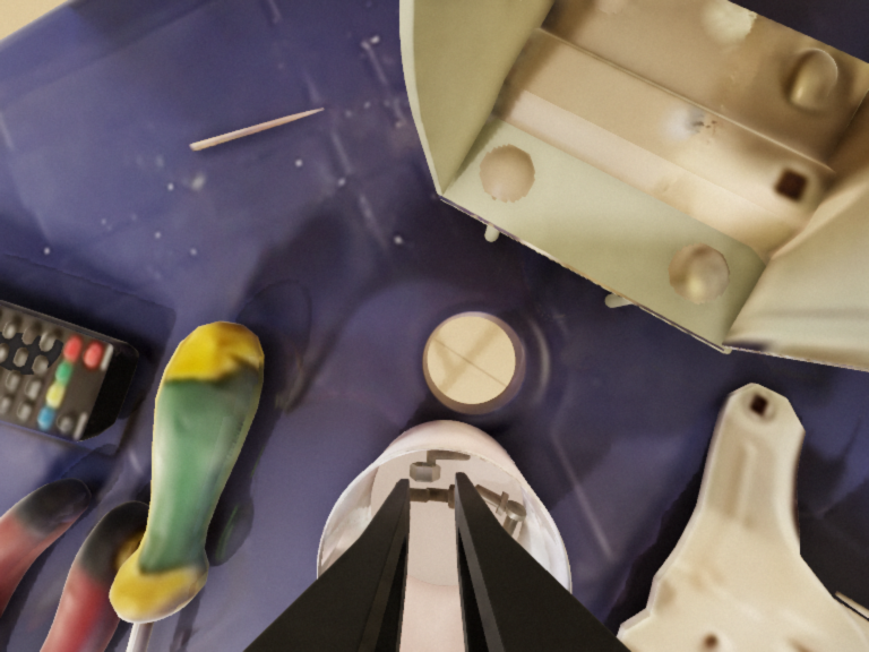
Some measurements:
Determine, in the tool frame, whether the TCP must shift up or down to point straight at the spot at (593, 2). up
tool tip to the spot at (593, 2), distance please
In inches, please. 5.6
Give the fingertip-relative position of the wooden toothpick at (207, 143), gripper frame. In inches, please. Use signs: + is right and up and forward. (-3.6, +4.5, +2.5)
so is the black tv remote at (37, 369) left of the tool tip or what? Yes
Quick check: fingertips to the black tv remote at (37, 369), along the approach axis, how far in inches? 1.0
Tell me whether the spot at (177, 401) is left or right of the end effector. left
